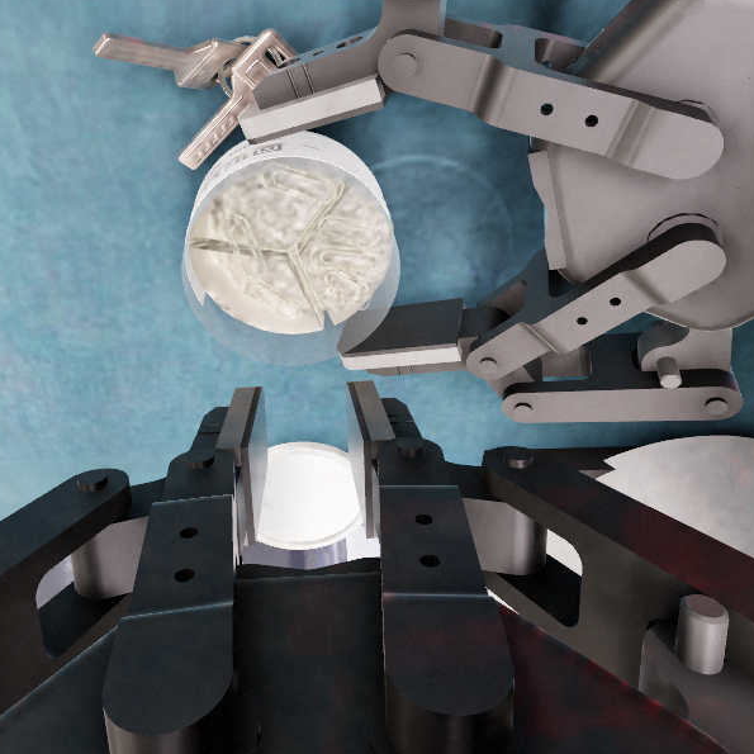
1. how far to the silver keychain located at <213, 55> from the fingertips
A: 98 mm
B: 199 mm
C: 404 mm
A: 98 mm
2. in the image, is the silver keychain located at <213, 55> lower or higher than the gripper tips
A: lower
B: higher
B: higher
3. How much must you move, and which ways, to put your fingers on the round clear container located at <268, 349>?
left by 11 mm, up by 11 mm, forward by 33 mm
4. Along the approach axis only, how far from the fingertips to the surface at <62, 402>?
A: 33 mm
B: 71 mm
B: 71 mm
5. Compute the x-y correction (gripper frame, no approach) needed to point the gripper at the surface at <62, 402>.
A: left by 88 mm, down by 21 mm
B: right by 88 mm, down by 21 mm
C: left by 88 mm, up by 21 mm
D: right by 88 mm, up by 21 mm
A: left by 88 mm, down by 21 mm
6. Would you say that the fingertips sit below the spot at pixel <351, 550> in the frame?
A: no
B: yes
A: no
